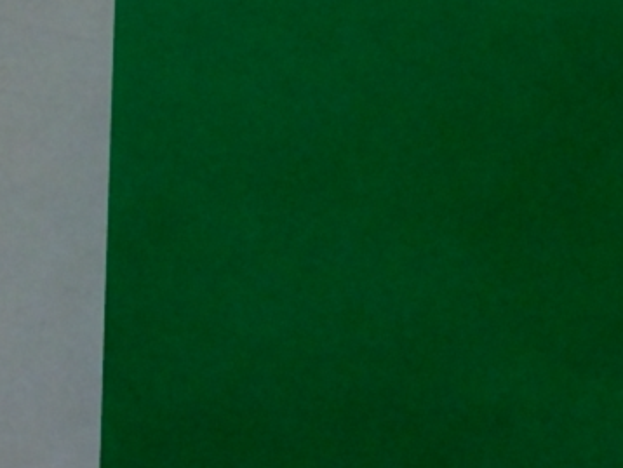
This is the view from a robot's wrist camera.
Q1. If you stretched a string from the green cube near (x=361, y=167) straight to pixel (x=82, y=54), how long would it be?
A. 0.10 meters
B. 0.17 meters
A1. B. 0.17 meters

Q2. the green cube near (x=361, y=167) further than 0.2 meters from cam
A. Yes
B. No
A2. B. No

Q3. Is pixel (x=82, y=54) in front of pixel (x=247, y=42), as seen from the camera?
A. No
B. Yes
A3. A. No

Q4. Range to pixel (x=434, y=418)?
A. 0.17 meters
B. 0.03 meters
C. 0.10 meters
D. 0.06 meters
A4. C. 0.10 meters

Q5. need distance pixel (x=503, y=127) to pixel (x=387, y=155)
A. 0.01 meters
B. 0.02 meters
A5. A. 0.01 meters

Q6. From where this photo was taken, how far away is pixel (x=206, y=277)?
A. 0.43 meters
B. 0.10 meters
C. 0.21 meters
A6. B. 0.10 meters

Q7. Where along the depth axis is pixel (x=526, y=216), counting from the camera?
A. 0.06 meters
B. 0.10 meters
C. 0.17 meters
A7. B. 0.10 meters

